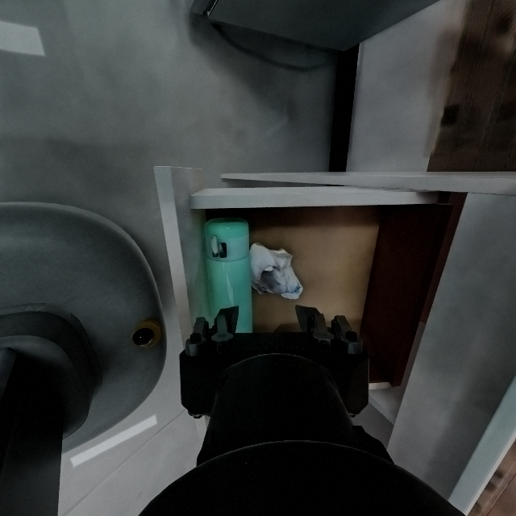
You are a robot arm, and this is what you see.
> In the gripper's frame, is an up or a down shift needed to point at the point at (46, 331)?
down
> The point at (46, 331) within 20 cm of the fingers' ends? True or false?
false
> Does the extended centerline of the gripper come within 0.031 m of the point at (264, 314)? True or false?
false
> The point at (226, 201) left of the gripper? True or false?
true
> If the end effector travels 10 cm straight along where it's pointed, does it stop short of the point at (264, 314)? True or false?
true
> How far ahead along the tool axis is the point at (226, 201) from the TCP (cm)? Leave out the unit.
2.0
